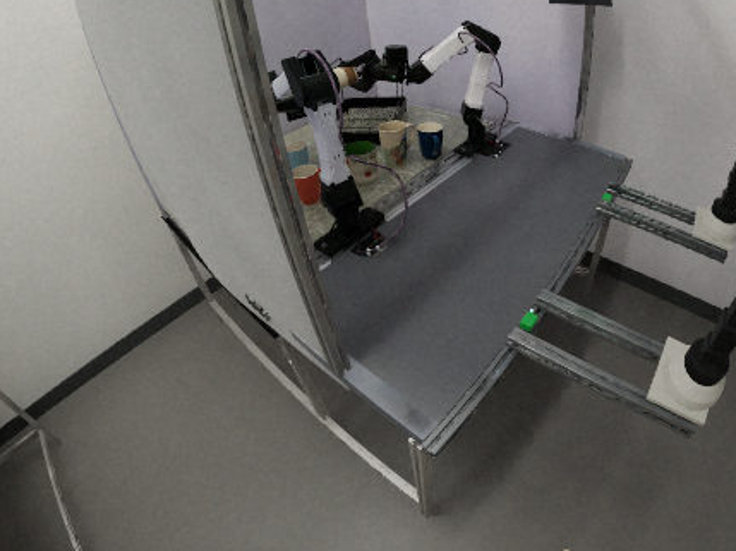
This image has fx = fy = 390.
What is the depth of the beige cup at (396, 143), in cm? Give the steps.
Actual size ≈ 16.0 cm
Opposite edges: (396, 120), (396, 167)
Apparent size = 167 - 120 = 47 px
Distance from the camera = focal length × actual size / apparent size = 390 × 16.0 / 47 = 132.8 cm
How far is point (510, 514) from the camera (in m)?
0.975
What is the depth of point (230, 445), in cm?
127.0
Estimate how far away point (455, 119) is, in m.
1.571
